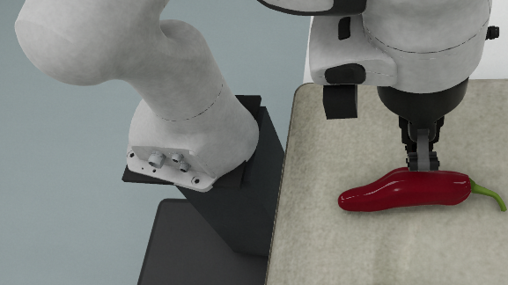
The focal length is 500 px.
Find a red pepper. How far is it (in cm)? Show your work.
Location: (457, 185)
Edges: (348, 189), (488, 189)
Apparent size = 488 - 348 = 140 px
Physical size ≈ 14.9 cm
Depth = focal length · physical size / apparent size = 500 · 14.9 / 140 = 53.2 cm
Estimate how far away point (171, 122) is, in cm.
67.3
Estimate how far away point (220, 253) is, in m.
1.129
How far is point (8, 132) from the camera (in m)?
1.887
